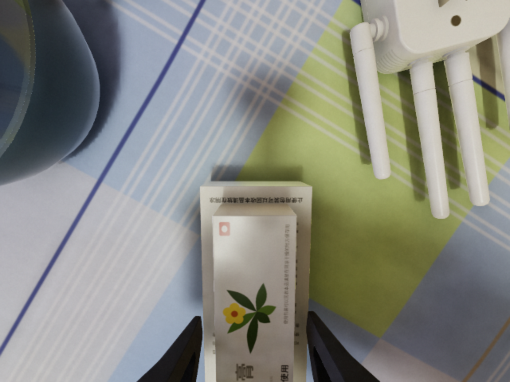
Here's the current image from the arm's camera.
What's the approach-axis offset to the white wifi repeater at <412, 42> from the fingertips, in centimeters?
5 cm
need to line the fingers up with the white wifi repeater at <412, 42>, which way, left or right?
right
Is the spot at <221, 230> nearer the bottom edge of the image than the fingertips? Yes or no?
no
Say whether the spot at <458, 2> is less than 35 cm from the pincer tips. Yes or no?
yes
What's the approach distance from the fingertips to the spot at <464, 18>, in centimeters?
5 cm
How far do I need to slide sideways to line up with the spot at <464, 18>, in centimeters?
right: 10 cm
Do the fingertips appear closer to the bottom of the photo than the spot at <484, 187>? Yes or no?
yes
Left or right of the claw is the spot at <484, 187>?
right
